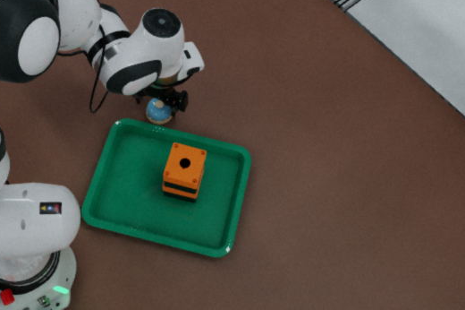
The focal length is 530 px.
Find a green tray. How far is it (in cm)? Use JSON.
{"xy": [125, 194], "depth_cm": 119.6}
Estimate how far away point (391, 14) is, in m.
1.491
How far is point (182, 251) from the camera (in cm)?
115.2
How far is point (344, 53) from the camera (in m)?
1.414
